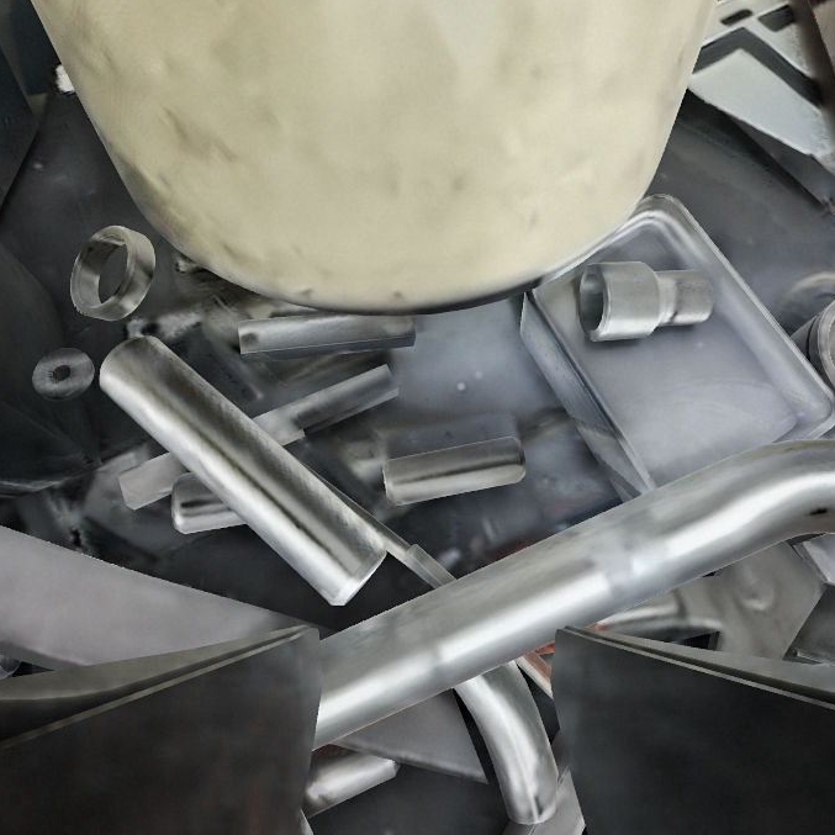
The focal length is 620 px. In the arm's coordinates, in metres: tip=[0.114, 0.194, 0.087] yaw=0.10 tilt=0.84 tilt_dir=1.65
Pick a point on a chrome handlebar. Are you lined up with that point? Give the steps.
Chrome handlebar: at (455, 644)
Going straight down, the gripper lands at: (423, 654)
Offset right in the picture ~ 0.007 m
Offset up in the picture ~ 0.002 m
Picture right, in the arm's axes = (cos(yaw), sin(yaw)) = (cos(0.10), sin(0.10)) = (0.995, 0.100)
Picture up, in the arm's axes = (-sin(yaw), cos(yaw)) = (-0.100, 0.995)
Move = offset right * picture right + offset up * picture up = 0.007 * (0.995, 0.100) + 0.002 * (-0.100, 0.995) = (0.007, 0.003) m
New position = tip + move = (0.114, 0.194) + (0.007, 0.003) = (0.121, 0.197) m
Length of the move = sqrt(0.007**2 + 0.003**2) = 0.008 m
Lined up (within 0.02 m)? 0.008 < 0.02, so yes
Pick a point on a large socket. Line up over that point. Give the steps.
Large socket: at (649, 295)
Going straight down, the gripper lands at: (423, 654)
Offset right in the picture ~ 0.079 m
Offset up in the picture ~ 0.112 m
Picture right, in the arm's axes = (cos(yaw), sin(yaw)) = (cos(0.10), sin(0.10)) = (0.995, 0.100)
Picture up, in the arm's axes = (-sin(yaw), cos(yaw)) = (-0.100, 0.995)
Move = offset right * picture right + offset up * picture up = 0.079 * (0.995, 0.100) + 0.112 * (-0.100, 0.995) = (0.067, 0.119) m
New position = tip + move = (0.114, 0.194) + (0.067, 0.119) = (0.181, 0.313) m
Length of the move = sqrt(0.067**2 + 0.119**2) = 0.137 m
Already lined up (within 0.02 m)? 0.137 >= 0.02, so no
